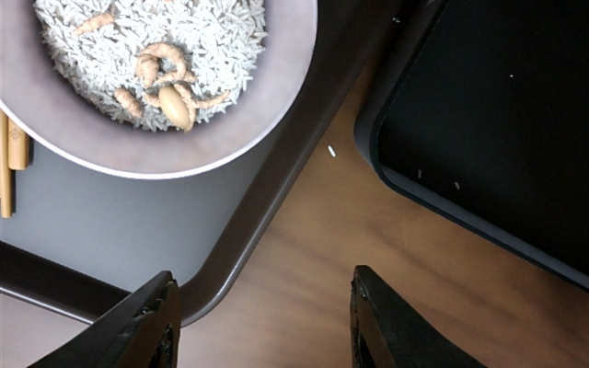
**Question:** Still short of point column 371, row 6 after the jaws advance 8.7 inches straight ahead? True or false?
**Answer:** False.

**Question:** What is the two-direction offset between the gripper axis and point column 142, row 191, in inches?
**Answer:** Left 2.4 inches / down 1.4 inches.

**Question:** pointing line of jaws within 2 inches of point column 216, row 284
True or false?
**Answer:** False.

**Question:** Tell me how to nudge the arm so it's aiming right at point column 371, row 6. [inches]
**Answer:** Right 2.0 inches / up 1.7 inches.

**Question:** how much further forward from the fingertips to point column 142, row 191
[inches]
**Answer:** About 4.3 inches.

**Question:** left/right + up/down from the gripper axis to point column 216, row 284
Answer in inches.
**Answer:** Left 1.1 inches / down 3.1 inches.

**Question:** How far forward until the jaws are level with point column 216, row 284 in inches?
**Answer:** About 3.6 inches.

